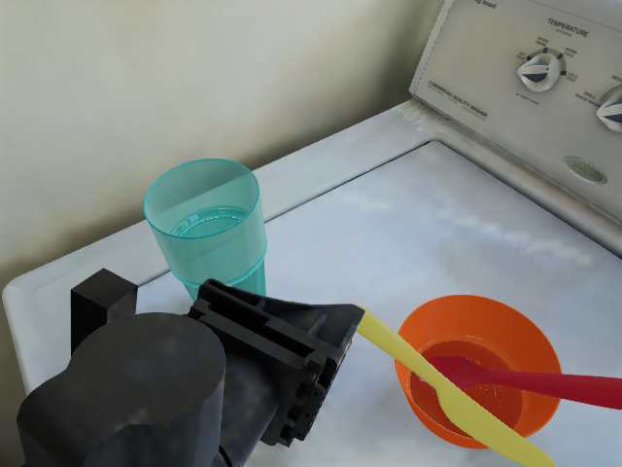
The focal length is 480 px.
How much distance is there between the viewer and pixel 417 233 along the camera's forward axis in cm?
50.5

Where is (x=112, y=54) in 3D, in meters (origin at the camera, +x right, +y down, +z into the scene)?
(-0.198, -0.178, 0.476)

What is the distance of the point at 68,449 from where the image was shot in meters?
0.151

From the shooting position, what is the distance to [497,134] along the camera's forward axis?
0.560 m

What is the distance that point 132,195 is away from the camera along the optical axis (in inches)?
23.03

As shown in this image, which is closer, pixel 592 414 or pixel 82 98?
pixel 592 414

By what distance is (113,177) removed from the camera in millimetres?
557

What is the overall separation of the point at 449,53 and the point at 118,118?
403 millimetres

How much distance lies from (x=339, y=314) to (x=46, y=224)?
15.20 inches

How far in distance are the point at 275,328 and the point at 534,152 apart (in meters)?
0.388

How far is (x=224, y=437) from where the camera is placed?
0.239 metres

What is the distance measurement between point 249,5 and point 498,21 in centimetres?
28.2

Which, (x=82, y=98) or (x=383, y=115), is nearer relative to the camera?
(x=82, y=98)

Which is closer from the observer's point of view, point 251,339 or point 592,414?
point 251,339

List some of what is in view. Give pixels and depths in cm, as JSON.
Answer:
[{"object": "yellow plastic knife", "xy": [523, 454], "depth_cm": 30.5}, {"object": "green cup", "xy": [220, 238], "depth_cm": 33.4}, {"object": "small washer knob", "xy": [540, 74], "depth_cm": 50.0}, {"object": "red utensil", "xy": [463, 372], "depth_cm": 38.2}]

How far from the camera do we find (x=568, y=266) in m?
0.463

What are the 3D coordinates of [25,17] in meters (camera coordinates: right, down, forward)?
(-0.250, -0.189, 0.419)

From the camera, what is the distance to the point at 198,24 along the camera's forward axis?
50.6cm
